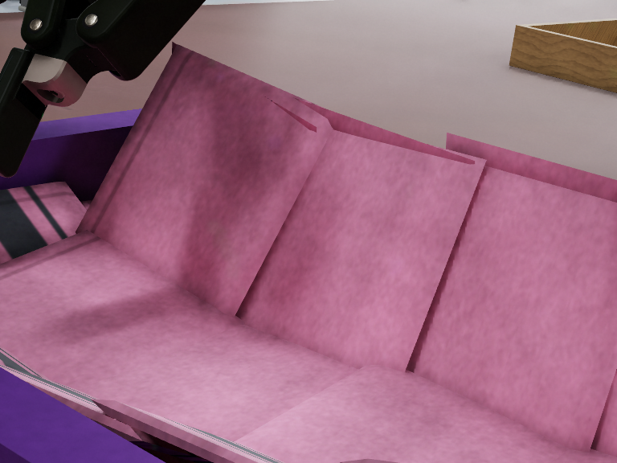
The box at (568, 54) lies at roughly 110.2 centimeters from the camera.
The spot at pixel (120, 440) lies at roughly 26.5 centimeters from the camera.
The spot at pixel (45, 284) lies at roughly 43.7 centimeters from the camera.
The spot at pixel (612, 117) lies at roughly 97.2 centimeters from the camera.
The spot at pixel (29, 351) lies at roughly 40.0 centimeters from the camera.
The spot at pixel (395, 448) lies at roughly 37.2 centimeters from the camera.
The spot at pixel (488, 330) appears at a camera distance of 41.5 centimeters.
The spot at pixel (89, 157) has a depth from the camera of 51.2 centimeters.
